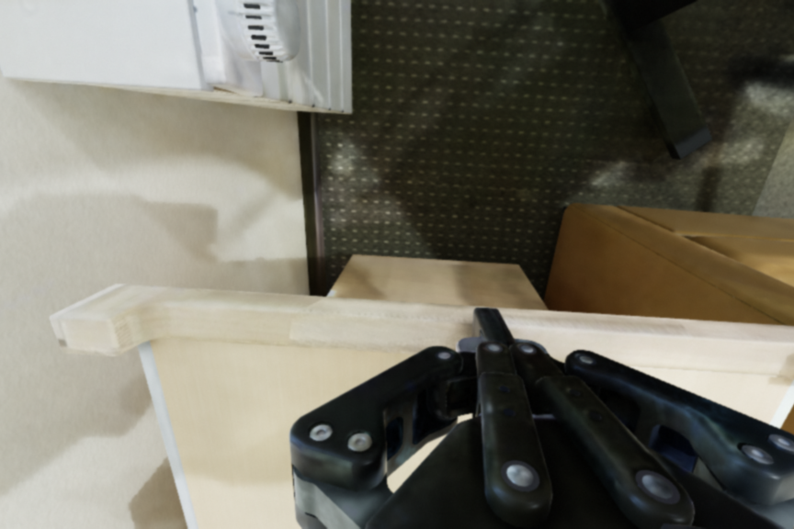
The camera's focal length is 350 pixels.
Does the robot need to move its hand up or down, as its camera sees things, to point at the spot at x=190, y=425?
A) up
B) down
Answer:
B)
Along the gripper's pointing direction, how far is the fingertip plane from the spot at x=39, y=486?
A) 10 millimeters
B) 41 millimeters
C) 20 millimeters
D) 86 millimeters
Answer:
B)
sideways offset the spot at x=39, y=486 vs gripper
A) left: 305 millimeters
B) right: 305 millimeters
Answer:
A)
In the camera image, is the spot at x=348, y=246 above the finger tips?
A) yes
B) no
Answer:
A)
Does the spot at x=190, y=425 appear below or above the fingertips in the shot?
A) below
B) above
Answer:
A)
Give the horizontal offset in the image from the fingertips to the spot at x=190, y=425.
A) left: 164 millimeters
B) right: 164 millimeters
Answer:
A)
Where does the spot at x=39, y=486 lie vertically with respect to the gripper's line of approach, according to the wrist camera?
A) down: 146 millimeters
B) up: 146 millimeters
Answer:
A)
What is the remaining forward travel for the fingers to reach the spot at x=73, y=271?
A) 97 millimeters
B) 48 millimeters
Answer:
A)
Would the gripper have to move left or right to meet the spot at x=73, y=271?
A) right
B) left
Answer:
B)
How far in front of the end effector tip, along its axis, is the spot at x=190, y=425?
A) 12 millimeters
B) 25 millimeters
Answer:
A)
